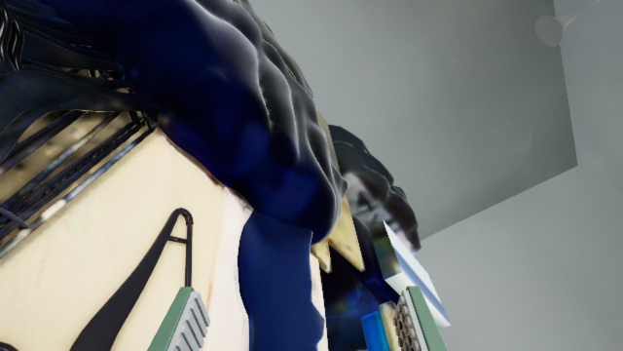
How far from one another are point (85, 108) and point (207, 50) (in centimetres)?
22.8

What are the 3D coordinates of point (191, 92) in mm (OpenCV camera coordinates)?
(-191, -132, 419)

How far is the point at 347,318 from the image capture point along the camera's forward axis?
48.30 inches

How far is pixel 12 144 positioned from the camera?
0.217 metres

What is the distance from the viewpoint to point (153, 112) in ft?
1.374

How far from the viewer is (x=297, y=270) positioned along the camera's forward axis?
1.637 ft

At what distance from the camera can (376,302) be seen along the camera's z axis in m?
1.308

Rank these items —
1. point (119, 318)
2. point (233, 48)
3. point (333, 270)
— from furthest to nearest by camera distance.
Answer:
point (333, 270)
point (233, 48)
point (119, 318)

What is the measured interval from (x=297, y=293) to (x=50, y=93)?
419mm

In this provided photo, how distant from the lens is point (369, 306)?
125.0 centimetres

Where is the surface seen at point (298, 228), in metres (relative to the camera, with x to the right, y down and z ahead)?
(-0.028, 0.113, 0.561)

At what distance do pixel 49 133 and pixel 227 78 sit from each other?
0.256 metres

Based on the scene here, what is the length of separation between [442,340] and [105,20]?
0.517 m

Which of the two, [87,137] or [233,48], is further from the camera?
[233,48]

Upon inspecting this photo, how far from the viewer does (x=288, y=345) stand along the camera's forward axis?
0.386 meters

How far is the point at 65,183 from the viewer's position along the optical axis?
0.875 feet

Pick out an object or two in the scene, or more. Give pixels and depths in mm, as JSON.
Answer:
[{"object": "black plastic hanger", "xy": [95, 329], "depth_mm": 229}]

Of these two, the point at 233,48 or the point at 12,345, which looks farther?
the point at 233,48
